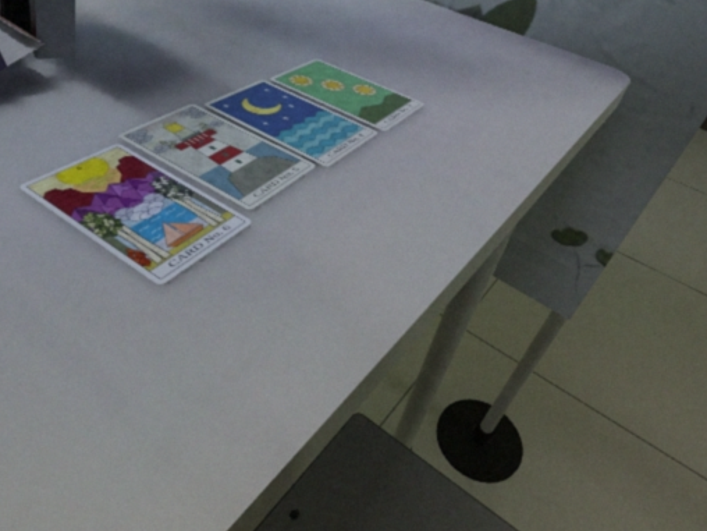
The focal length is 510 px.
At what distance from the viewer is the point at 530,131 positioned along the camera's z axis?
36.8cm

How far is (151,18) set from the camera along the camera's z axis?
421 mm

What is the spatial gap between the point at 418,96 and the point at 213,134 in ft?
0.538

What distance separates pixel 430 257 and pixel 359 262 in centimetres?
3.7

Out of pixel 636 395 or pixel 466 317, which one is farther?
pixel 636 395

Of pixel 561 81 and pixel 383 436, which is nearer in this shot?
pixel 561 81

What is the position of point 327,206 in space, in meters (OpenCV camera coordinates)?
(-0.014, -0.031, 0.270)

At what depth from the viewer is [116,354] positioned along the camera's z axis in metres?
0.187

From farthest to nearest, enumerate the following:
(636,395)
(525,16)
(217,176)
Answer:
(636,395)
(525,16)
(217,176)

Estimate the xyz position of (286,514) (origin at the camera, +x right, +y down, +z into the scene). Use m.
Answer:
(-0.072, 0.266, 0.545)

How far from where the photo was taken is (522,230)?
2.101 feet

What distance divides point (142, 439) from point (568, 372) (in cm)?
116.3

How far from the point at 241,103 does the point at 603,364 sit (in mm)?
1140

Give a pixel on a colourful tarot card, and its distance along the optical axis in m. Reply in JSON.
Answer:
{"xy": [134, 211], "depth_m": 0.243}

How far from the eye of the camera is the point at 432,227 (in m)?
0.270

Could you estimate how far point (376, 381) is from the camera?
216mm

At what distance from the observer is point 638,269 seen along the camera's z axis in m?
1.480

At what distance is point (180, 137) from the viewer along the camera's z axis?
0.968 feet
